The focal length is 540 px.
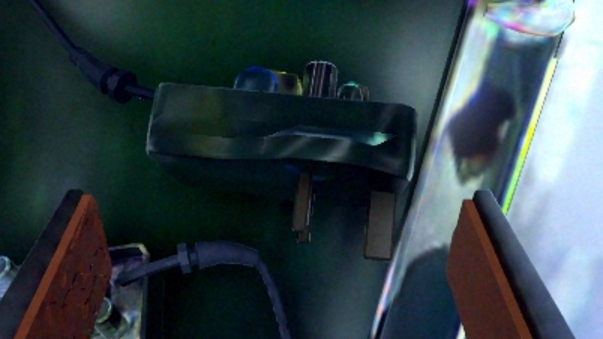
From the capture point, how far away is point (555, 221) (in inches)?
7.00

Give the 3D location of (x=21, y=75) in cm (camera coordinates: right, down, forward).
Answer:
(-10.1, -3.4, 19.4)

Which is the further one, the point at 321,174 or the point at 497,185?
the point at 497,185

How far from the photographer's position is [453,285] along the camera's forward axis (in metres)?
0.133

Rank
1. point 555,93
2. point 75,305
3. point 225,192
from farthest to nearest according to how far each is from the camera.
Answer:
point 225,192, point 555,93, point 75,305

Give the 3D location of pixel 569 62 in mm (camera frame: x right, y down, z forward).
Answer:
(83, -33, 170)

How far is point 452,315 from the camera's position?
187 mm

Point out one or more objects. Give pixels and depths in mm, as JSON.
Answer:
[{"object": "dark cable", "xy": [221, 249], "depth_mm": 176}, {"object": "black electronic module", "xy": [200, 128], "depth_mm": 144}]

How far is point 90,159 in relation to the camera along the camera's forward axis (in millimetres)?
197

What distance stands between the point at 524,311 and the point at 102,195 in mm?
151

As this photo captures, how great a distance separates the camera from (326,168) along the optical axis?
0.139m

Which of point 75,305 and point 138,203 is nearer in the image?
point 75,305

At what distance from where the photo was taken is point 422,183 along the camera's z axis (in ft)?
0.594

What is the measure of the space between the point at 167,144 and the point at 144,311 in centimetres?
5.7

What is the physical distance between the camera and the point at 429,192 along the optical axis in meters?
0.181

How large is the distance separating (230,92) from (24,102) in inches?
3.79

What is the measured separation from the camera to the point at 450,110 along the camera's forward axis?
177 millimetres

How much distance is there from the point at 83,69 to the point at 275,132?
0.220 feet
